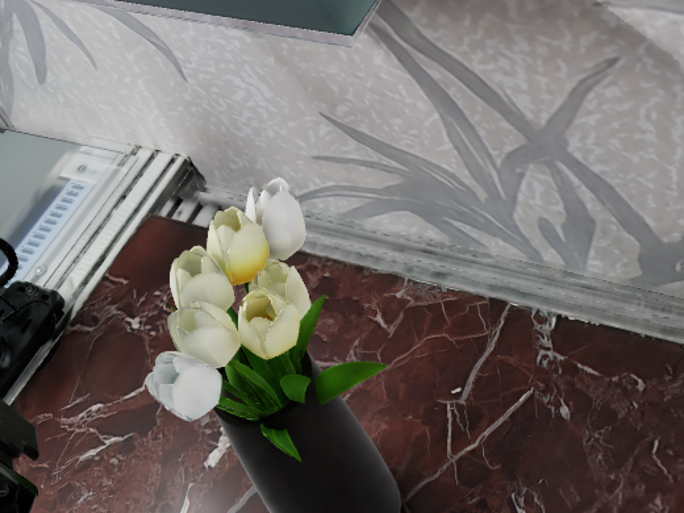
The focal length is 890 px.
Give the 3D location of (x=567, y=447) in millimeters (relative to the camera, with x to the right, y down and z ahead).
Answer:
(178, 151, 710)

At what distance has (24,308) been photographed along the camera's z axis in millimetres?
920

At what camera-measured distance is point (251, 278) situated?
0.496 metres

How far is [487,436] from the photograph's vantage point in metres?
0.733

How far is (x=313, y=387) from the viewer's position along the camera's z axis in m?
0.553

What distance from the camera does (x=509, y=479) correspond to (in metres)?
0.706

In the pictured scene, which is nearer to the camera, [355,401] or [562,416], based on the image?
[562,416]

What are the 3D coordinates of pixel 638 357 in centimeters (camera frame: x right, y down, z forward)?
(24.4, 8.3, 74.3)

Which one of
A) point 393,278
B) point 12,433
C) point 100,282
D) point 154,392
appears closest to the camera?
point 12,433

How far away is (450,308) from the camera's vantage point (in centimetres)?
81.8

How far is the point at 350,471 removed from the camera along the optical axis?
0.611 metres

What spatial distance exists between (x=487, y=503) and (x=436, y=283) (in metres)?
0.219

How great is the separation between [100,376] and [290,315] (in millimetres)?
461

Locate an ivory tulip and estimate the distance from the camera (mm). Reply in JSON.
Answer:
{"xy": [195, 334], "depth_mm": 461}

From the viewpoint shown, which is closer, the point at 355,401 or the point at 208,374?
the point at 208,374

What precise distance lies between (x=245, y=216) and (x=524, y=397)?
13.98 inches

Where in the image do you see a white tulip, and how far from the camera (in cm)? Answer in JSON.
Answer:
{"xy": [179, 386], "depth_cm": 45.3}

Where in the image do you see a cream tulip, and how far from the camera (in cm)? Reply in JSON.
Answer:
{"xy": [230, 240], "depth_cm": 48.0}

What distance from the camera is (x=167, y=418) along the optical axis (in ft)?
2.688

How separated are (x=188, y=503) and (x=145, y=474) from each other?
0.055m
